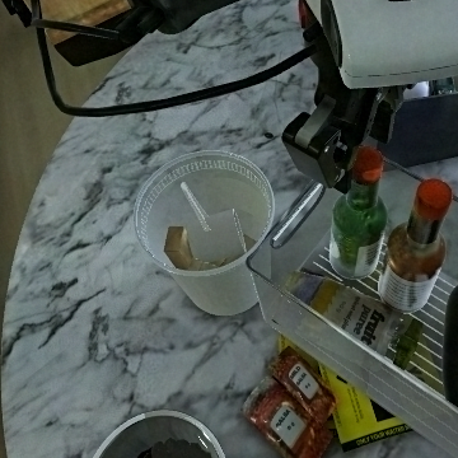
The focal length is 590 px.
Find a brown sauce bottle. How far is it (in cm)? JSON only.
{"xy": [397, 289], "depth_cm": 51.8}
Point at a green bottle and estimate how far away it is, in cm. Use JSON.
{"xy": [350, 238], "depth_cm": 50.8}
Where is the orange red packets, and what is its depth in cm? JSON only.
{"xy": [275, 411], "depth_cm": 51.3}
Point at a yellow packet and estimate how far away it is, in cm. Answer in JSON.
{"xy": [356, 412], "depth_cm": 51.5}
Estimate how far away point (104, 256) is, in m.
0.618
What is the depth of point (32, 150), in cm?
163.6
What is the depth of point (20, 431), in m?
0.526
